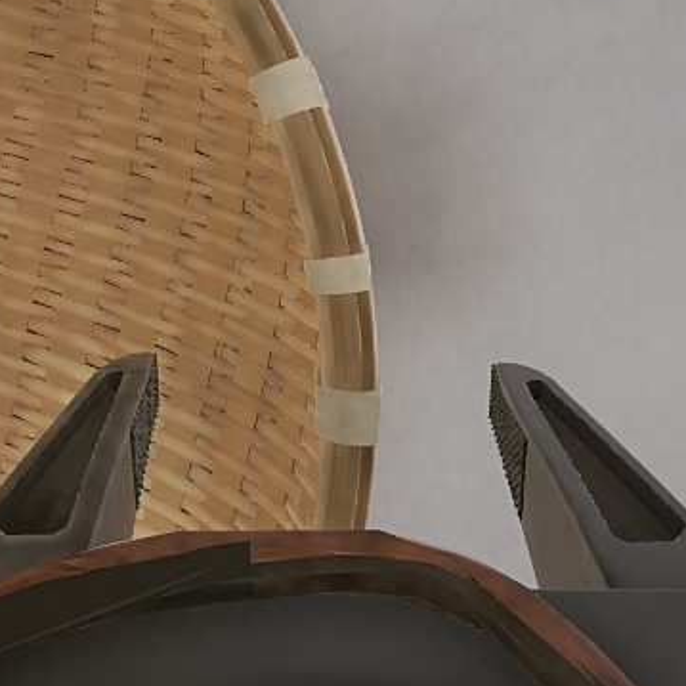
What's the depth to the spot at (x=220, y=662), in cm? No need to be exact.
9 cm.
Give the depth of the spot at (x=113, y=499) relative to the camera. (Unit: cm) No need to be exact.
14 cm.
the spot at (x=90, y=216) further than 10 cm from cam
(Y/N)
Y.
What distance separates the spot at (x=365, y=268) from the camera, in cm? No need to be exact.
18 cm.
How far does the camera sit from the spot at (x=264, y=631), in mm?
92 mm.
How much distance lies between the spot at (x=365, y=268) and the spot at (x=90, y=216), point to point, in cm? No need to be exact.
10 cm.
